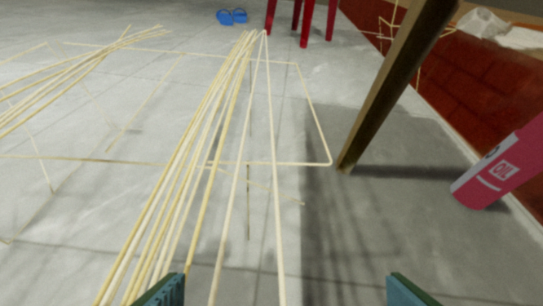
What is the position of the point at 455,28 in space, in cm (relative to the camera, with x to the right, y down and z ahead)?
(61.4, -41.4, 63.0)

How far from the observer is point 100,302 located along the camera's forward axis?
104 mm

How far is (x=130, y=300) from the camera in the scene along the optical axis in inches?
4.10

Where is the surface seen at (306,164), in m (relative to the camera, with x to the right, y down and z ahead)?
(0.033, 0.011, 0.181)

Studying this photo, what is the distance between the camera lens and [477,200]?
1.190ft

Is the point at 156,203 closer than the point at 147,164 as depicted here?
Yes

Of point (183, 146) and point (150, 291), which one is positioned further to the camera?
point (183, 146)

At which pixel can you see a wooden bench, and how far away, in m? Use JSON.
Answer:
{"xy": [385, 89], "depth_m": 0.286}

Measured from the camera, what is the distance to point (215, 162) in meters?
0.17

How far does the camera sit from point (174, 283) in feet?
0.25

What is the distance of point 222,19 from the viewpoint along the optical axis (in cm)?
131.7

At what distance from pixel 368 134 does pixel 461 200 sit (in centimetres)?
25.2

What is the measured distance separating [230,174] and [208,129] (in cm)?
5.2

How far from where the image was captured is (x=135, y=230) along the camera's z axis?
0.431 ft

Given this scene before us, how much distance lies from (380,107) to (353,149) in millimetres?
95

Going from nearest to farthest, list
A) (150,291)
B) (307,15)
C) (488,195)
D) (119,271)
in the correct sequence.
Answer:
(150,291) < (119,271) < (488,195) < (307,15)

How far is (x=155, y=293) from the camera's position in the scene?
0.231ft
